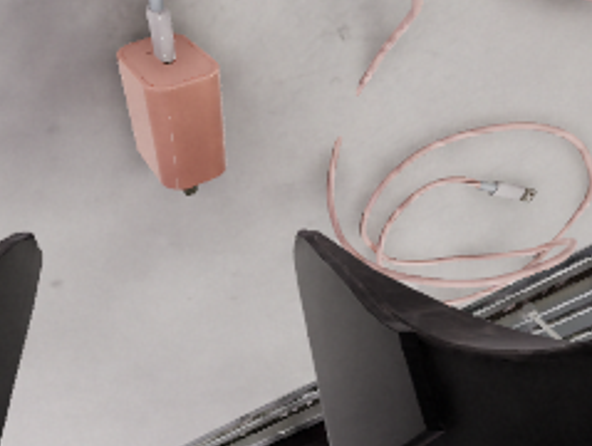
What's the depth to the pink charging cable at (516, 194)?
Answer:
273 millimeters
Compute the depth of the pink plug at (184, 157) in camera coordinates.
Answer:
174 millimeters
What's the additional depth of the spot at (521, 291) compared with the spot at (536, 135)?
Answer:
117 millimeters
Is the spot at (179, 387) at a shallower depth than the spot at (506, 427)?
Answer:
no
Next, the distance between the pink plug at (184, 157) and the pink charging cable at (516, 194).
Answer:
175 millimeters
